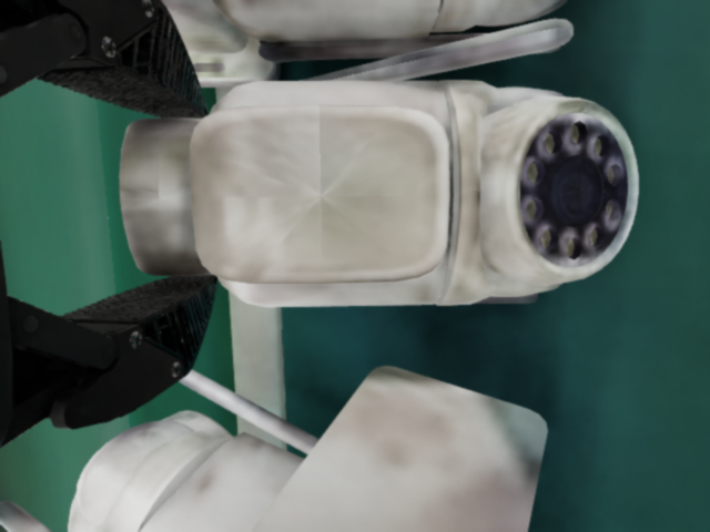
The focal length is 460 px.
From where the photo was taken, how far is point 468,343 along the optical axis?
0.756 ft

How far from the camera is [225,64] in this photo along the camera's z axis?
0.793ft

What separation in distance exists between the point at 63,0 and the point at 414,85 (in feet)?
0.329

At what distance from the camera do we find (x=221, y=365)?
313mm

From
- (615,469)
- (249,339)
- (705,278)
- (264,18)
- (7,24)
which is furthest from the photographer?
(249,339)

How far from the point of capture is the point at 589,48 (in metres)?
0.189

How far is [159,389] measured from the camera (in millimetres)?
139

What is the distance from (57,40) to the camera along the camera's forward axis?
0.325 ft

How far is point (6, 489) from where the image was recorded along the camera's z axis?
47.9 centimetres

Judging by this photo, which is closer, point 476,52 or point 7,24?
point 7,24

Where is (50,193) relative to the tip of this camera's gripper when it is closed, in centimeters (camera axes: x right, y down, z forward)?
(-18.2, -2.9, 17.2)

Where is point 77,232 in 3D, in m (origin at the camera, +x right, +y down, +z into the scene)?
(-0.219, -0.027, 0.362)

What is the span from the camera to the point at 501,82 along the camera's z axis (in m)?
0.206

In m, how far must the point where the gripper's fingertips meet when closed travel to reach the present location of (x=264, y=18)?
0.075

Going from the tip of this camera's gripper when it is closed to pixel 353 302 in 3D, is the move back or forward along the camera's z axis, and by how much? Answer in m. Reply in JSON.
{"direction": "back", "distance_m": 0.031}

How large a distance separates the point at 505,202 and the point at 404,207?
0.100 ft

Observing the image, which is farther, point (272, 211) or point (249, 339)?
point (249, 339)

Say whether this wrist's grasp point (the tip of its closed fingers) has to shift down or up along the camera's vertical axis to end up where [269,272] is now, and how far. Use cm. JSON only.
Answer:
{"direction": "down", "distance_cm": 3.1}

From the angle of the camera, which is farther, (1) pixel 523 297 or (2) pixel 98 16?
(1) pixel 523 297

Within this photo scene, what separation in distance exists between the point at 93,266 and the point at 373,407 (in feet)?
0.982

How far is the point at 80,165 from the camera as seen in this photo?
0.348 meters

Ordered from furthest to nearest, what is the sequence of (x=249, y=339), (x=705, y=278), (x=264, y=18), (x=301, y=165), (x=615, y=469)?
(x=249, y=339)
(x=615, y=469)
(x=705, y=278)
(x=264, y=18)
(x=301, y=165)

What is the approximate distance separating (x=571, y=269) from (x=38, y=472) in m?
0.518

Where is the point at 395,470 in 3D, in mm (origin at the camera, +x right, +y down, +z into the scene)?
(11, 57, 129)

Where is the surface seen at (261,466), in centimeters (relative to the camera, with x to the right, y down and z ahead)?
(-4.1, 8.7, 19.9)

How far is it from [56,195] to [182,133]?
0.284 m

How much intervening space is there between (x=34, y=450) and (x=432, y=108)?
19.61 inches
